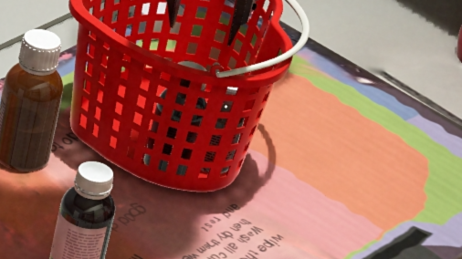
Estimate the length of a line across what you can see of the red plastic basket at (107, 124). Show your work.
Physical size ≈ 17.2 cm
Edges: (72, 93), (270, 93)
Size in pixels = 270 − 72 = 198 px
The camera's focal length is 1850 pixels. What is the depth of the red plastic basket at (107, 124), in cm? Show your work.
Distance = focal length × physical size / size in pixels = 1850 × 17.2 / 198 = 160.7 cm
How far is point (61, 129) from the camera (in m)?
1.606
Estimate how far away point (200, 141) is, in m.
1.524
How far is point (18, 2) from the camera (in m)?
2.271
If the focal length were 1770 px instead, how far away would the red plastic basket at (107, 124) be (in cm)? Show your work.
Distance = focal length × physical size / size in pixels = 1770 × 17.2 / 198 = 153.8 cm
